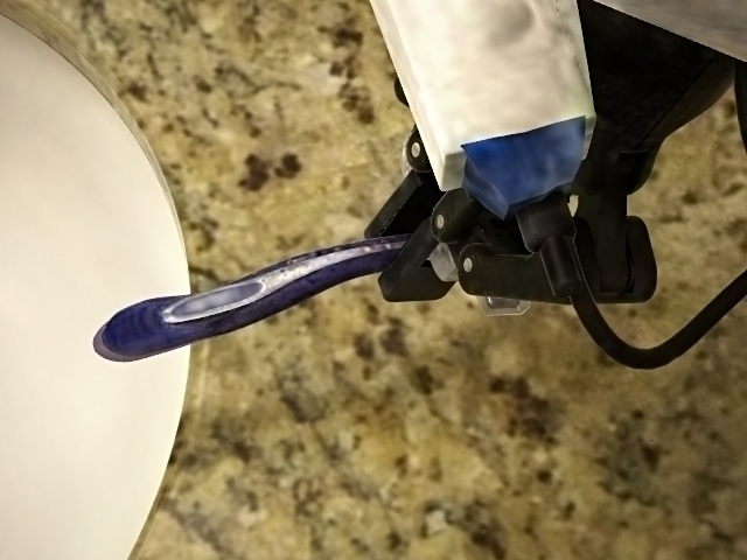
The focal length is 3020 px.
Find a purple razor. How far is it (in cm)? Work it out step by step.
Pixel: (229, 306)
Opposite edges: (248, 275), (261, 320)
Span in pixels = sqrt((261 - 248)**2 + (320 - 275)**2) = 47 px
Physical span ~ 1.4 cm
Depth = focal length * physical span / span in pixels = 3020 * 1.4 / 47 = 90.0 cm
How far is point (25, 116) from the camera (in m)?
1.07
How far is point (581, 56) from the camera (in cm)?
70.2
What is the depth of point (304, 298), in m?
0.88
